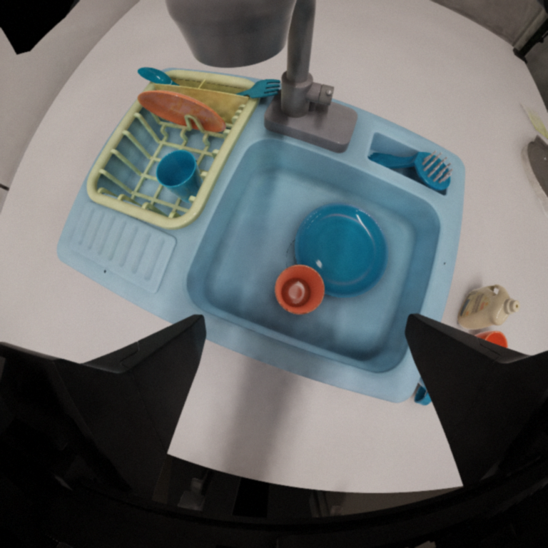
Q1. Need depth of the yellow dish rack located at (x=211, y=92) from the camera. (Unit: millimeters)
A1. 231 mm

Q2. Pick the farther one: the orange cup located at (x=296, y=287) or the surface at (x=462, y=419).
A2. the orange cup located at (x=296, y=287)

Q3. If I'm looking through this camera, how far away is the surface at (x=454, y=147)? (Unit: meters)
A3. 0.33 m

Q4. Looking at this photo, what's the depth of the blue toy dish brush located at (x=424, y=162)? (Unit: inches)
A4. 8 in

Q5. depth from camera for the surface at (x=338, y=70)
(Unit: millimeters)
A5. 353 mm

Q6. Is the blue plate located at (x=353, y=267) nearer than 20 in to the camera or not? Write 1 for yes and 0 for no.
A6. 1

